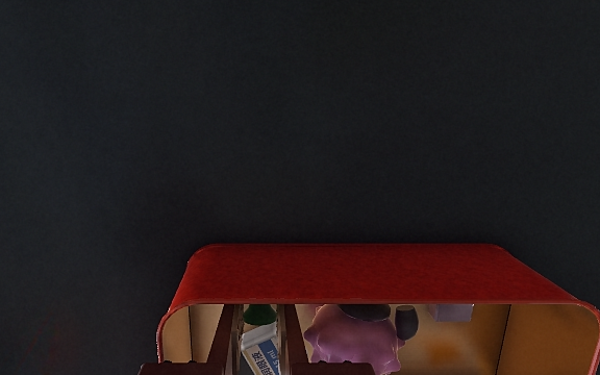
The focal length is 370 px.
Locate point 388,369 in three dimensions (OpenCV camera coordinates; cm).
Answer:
(3.8, 8.1, 16.5)

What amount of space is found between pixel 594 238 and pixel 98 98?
0.261 m

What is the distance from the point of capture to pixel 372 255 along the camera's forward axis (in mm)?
183

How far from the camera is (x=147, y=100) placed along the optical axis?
169mm

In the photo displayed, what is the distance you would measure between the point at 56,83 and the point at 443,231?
20.3 centimetres

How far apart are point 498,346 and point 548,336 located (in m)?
0.038

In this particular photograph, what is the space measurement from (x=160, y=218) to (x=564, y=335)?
7.66 inches

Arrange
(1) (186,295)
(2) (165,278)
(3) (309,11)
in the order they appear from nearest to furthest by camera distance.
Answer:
(1) (186,295)
(3) (309,11)
(2) (165,278)

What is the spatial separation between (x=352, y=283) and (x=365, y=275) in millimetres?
10

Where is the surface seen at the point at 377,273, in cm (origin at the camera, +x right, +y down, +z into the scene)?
(3.3, 3.8, 16.5)

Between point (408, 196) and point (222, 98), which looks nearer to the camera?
point (222, 98)

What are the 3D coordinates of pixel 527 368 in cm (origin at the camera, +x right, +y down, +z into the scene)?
(11.3, 9.1, 19.5)

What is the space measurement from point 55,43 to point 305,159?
126 mm

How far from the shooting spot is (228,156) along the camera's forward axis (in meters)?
0.179

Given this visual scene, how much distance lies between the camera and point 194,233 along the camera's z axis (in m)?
0.187

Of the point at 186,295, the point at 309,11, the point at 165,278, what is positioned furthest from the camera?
the point at 165,278

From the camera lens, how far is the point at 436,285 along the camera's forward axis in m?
0.157

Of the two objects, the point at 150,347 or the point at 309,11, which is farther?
the point at 150,347

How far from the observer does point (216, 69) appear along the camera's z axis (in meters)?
0.169

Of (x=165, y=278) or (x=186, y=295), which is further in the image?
(x=165, y=278)

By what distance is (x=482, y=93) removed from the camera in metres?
0.184

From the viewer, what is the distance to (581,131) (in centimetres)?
19.3

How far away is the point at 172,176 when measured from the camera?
17.9 centimetres
